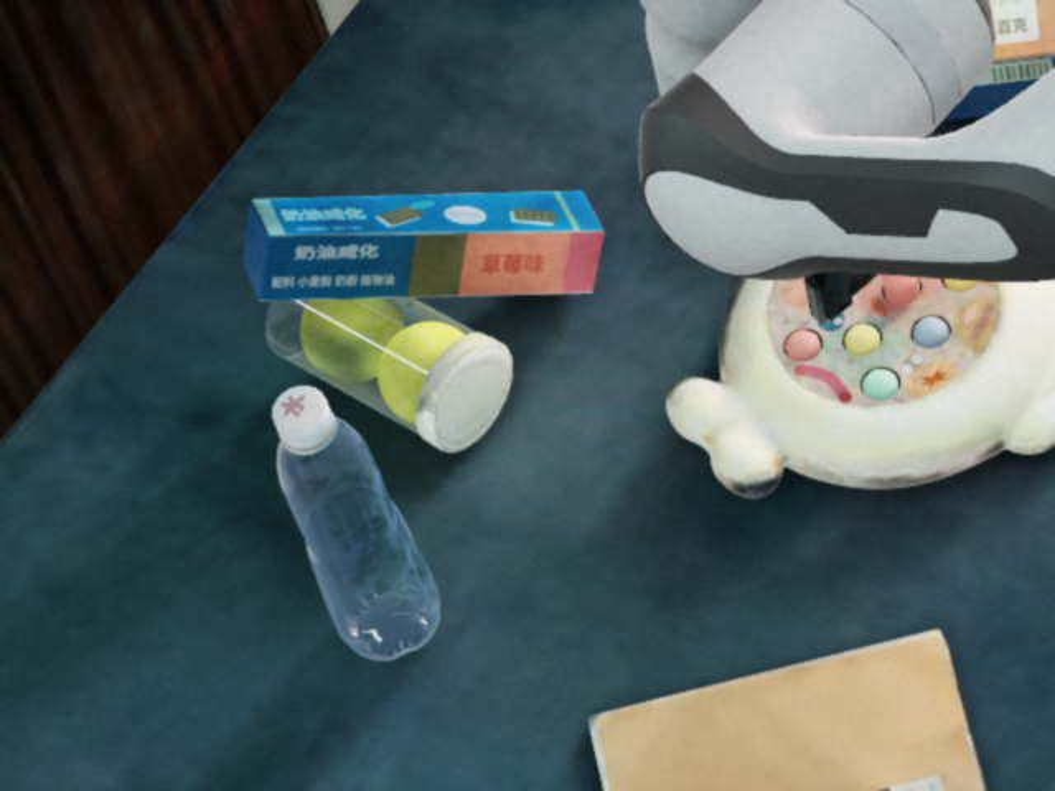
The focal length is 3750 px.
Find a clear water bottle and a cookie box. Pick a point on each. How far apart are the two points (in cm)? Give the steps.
Clear water bottle: pixel (384, 625), depth ≈ 216.5 cm
Cookie box: pixel (391, 233), depth ≈ 224.4 cm
Difference in the image plane ≈ 23.0 cm
Depth difference = 224.4 - 216.5 = 7.9 cm
Straight-line distance = sqrt(difference in the image plane^2 + depth difference^2) = sqrt(23.0^2 + 7.9^2) = 24.3 cm
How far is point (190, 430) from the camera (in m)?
2.327
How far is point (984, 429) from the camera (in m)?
2.177
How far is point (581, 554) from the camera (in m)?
2.225
